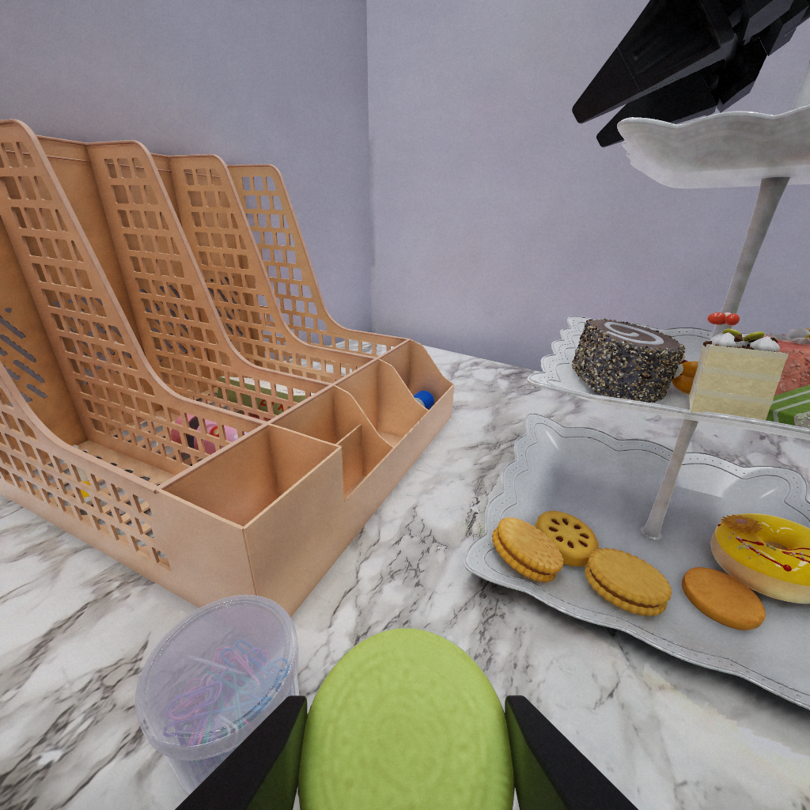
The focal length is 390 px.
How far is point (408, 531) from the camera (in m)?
0.307
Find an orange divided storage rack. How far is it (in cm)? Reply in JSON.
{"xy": [159, 211], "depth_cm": 34.3}
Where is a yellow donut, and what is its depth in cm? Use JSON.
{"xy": [771, 541], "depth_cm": 27.1}
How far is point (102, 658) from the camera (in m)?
0.213
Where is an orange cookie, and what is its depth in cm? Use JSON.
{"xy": [731, 605], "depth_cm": 24.3}
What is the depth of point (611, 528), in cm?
31.2
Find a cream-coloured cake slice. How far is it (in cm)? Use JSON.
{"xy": [742, 372], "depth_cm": 17.1}
